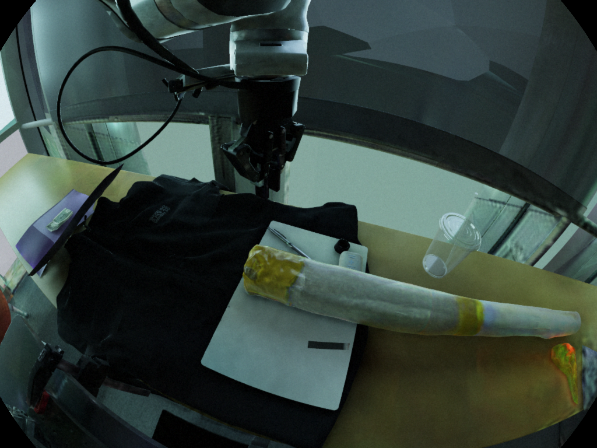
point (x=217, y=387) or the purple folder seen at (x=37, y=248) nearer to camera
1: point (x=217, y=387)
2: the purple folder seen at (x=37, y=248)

1

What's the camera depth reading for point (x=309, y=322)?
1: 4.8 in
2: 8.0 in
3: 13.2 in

3

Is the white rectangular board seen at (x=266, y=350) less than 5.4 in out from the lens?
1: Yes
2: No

2

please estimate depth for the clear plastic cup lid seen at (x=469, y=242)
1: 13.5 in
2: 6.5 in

1

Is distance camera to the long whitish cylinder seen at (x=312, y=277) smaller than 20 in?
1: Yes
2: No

1

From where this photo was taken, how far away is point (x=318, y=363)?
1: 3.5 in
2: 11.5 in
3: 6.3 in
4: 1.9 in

2

